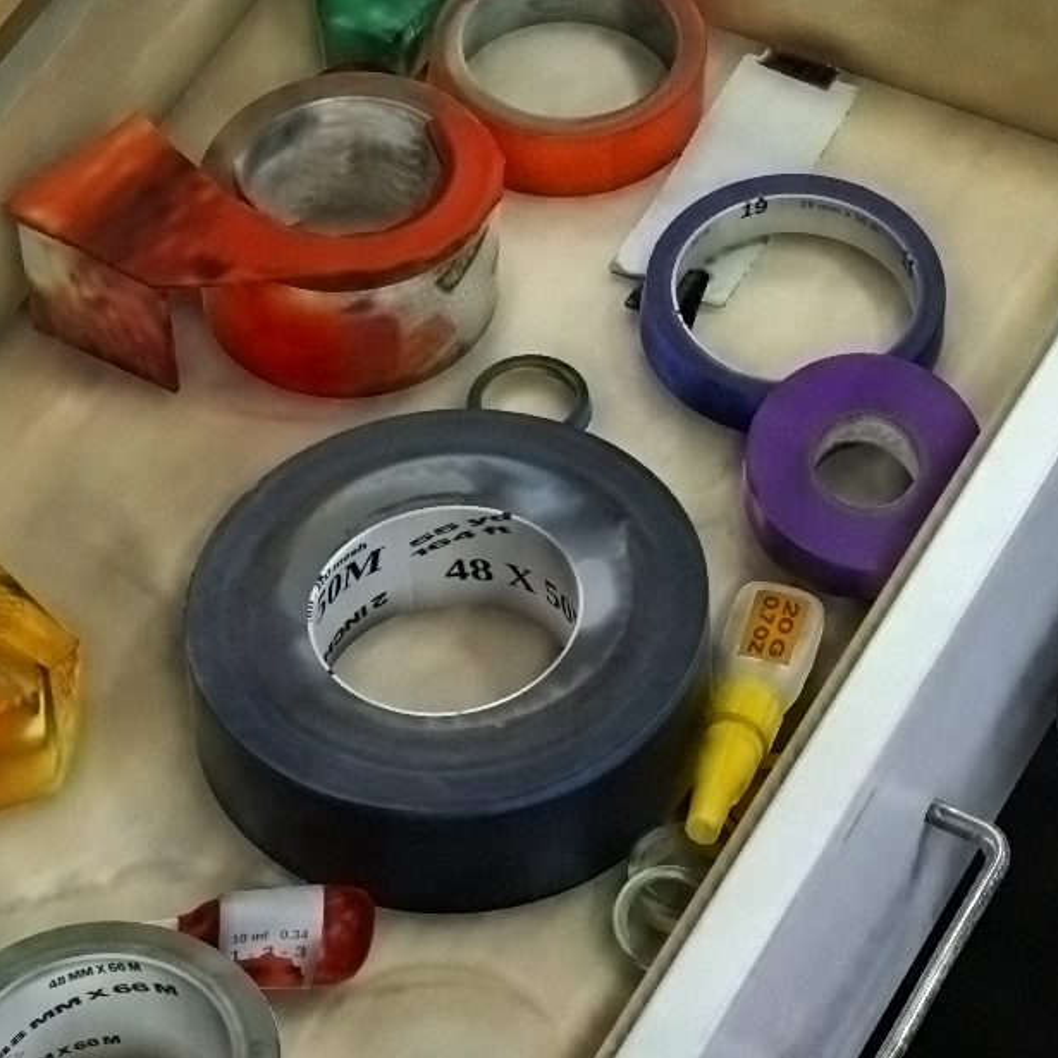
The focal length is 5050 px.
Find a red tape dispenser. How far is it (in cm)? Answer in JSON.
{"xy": [105, 288], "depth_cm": 155.0}
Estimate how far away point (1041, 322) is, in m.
1.574
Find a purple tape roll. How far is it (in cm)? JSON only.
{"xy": [936, 425], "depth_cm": 150.9}
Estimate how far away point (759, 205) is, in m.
1.588
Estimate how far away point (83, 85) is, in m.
1.583
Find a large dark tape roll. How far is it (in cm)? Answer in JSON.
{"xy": [338, 805], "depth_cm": 140.9}
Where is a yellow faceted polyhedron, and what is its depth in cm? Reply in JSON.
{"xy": [18, 687], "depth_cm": 144.0}
